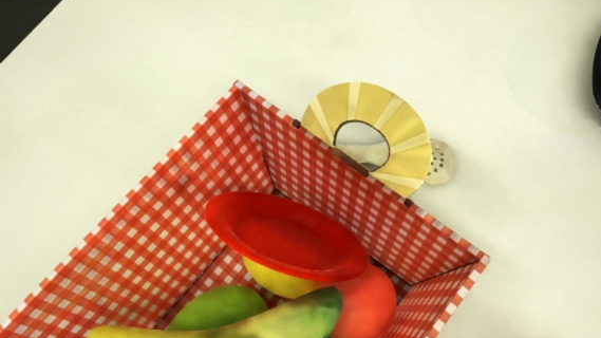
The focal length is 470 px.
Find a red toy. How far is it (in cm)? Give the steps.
Pixel: (324, 247)
Edge pixels: (205, 209), (369, 264)
Span in pixels = sqrt((369 - 205)**2 + (264 - 209)**2) = 173 px
Real span ~ 10.2 cm
Depth = focal length * real span / span in pixels = 470 * 10.2 / 173 = 27.7 cm
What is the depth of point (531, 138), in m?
0.364
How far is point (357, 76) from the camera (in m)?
0.390
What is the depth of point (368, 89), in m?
0.258
